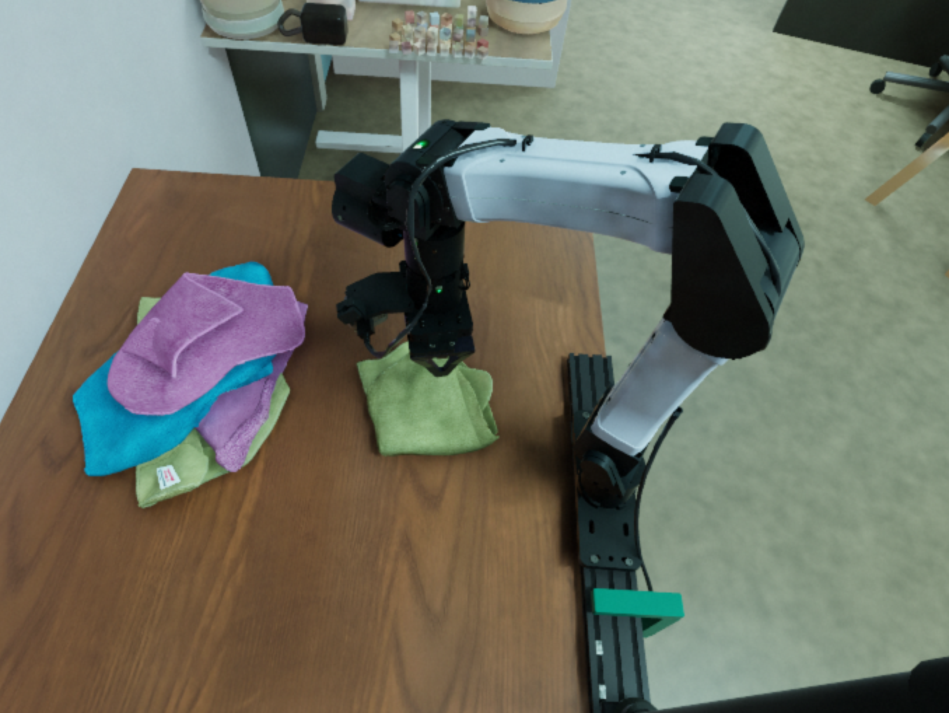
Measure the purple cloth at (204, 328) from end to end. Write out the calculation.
Actual size ≈ 25.8 cm
Edge pixels: (107, 381), (286, 285)
Size in pixels = √((286 − 107)² + (381 − 285)²) = 203 px
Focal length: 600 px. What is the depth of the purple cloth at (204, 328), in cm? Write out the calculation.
Distance from the camera = focal length × actual size ÷ size in pixels = 600 × 25.8 ÷ 203 = 76.3 cm
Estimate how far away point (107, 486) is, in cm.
73.8
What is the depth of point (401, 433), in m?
0.763
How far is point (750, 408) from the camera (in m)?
1.718
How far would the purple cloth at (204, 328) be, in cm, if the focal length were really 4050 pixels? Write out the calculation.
Distance from the camera = focal length × actual size ÷ size in pixels = 4050 × 25.8 ÷ 203 = 514.7 cm
